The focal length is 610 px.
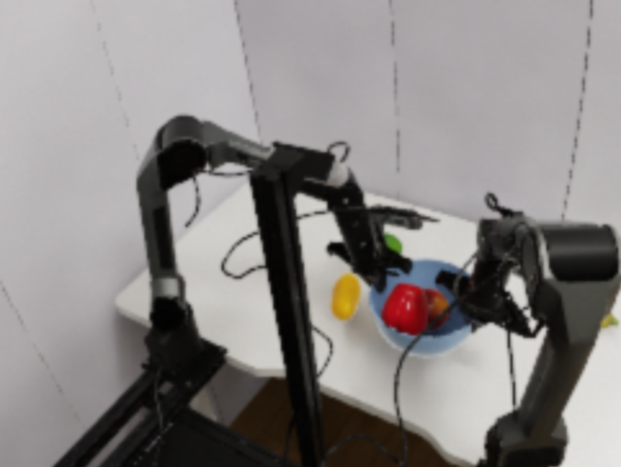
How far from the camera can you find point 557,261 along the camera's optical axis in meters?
0.55

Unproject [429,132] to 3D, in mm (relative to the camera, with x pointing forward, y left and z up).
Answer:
(1345, -264, 227)

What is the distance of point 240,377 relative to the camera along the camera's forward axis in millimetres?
1871

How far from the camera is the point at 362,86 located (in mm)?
1370

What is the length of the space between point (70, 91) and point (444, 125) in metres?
0.77

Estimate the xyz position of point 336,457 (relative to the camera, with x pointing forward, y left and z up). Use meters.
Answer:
(1.769, -0.086, -0.675)

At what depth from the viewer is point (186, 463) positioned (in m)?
0.93

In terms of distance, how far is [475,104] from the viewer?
1.24 meters

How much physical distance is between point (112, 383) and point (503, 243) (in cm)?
101.2

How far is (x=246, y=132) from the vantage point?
1579mm

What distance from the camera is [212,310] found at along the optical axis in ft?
4.09

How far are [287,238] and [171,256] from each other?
1.186ft

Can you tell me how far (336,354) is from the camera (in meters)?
1.12

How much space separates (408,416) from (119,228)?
722 millimetres
